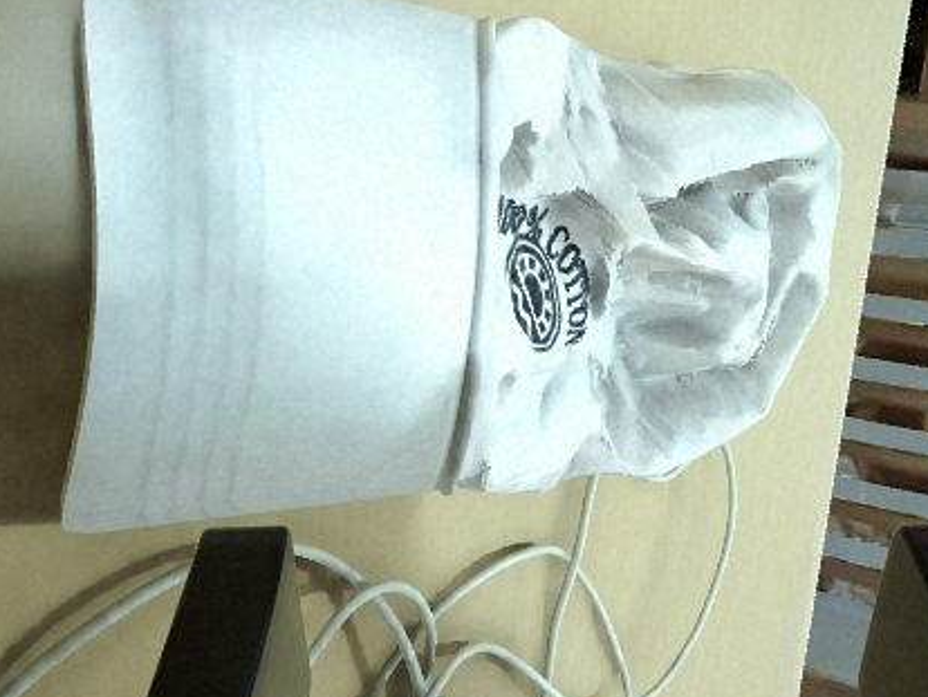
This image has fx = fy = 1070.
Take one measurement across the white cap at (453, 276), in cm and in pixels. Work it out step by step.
Real size ~ 10.0 cm
Edge pixels: (444, 495), (464, 15)
Size in the image = sqrt((464 - 444)**2 + (495 - 15)**2) = 480 px
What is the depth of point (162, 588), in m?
0.217
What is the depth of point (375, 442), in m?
0.197
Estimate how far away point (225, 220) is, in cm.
16.0
